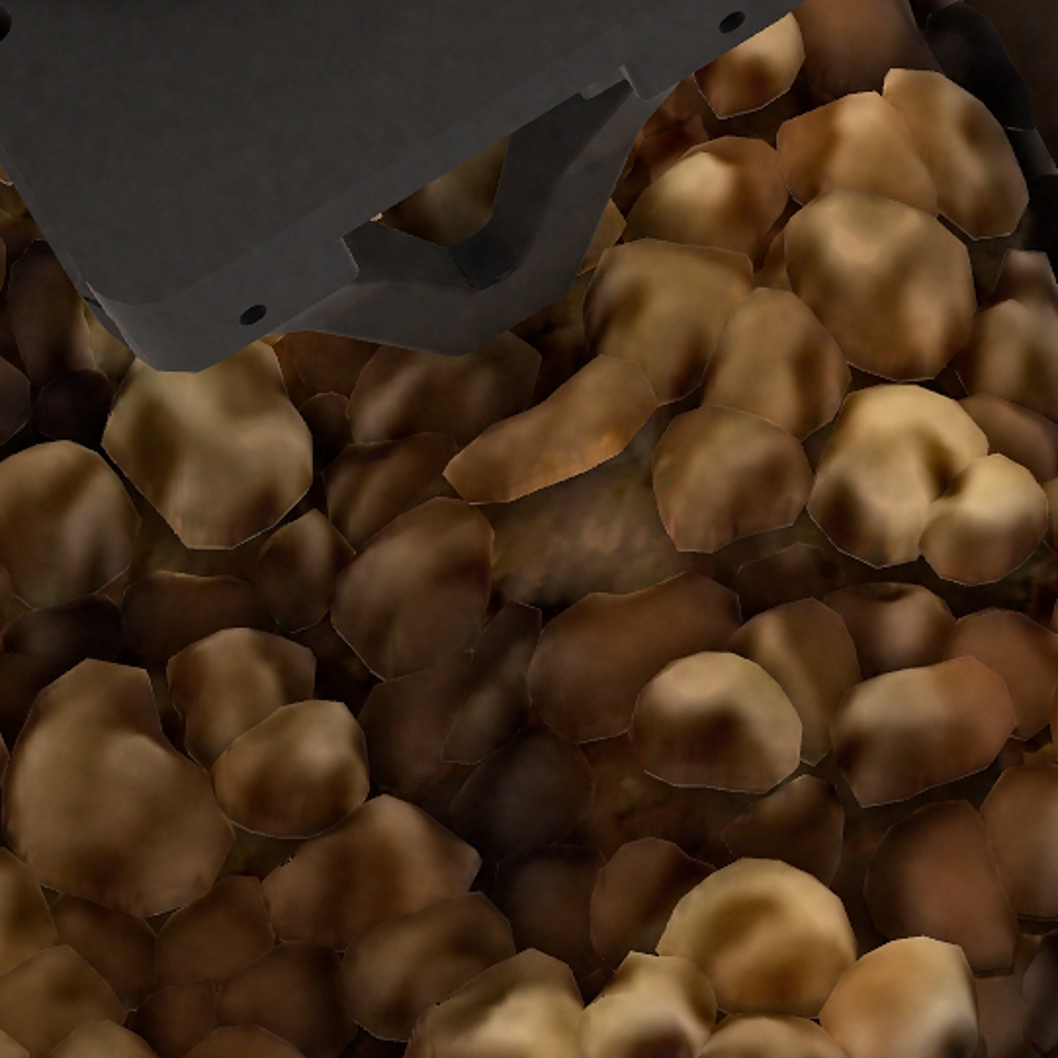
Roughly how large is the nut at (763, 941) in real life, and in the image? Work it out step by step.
True size ≈ 1.6 cm
Edge pixels: (688, 892), (834, 987)
Size in pixels = √((834 − 688)² + (987 − 892)²) = 174 px
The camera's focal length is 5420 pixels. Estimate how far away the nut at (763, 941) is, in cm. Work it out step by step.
Distance from the camera = focal length × true size ÷ size in pixels = 5420 × 1.6 ÷ 174 = 49.8 cm
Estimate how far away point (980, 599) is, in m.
0.521
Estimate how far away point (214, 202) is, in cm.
42.9
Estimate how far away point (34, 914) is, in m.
0.522
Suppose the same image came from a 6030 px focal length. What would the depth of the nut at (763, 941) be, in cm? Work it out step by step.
Distance from the camera = focal length × true size ÷ size in pixels = 6030 × 1.6 ÷ 174 = 55.4 cm
